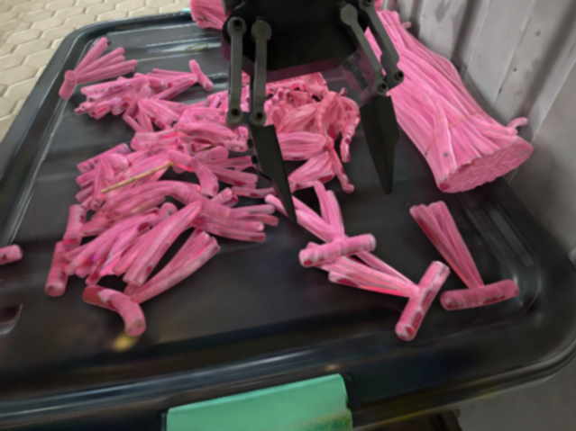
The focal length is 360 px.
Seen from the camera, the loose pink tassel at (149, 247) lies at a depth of 0.255 m.
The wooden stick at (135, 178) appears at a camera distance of 0.300 m.
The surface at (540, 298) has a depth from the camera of 0.252 m.
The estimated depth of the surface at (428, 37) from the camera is 0.442 m.
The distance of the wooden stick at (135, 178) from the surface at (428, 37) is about 0.381 m.
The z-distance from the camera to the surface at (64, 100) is 0.478 m.
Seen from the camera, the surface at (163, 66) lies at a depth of 0.515 m.
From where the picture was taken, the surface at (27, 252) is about 0.307 m away.
